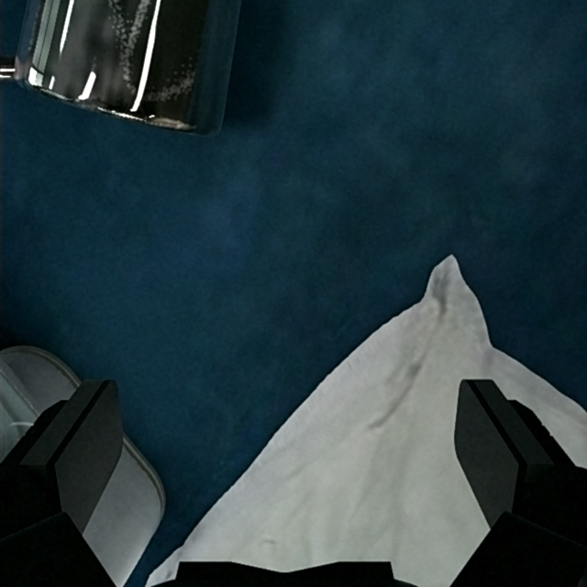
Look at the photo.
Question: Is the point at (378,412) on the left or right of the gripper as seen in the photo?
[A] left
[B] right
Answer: [B] right

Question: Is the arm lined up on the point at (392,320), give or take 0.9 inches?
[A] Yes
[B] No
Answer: [B] No

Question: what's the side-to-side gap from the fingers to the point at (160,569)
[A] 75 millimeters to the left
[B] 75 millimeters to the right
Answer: [A] 75 millimeters to the left

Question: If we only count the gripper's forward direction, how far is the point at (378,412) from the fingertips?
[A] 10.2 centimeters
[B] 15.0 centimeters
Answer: [A] 10.2 centimeters

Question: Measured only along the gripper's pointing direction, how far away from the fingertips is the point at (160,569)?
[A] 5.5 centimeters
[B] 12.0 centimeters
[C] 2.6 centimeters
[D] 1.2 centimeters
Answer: [B] 12.0 centimeters

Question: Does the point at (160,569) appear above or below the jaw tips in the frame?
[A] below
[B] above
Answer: [A] below

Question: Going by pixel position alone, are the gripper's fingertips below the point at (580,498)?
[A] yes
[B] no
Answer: [B] no

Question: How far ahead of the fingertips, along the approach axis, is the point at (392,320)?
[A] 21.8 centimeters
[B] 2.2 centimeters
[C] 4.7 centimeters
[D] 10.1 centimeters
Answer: [D] 10.1 centimeters

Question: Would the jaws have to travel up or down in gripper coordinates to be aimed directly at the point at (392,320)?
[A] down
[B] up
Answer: [A] down

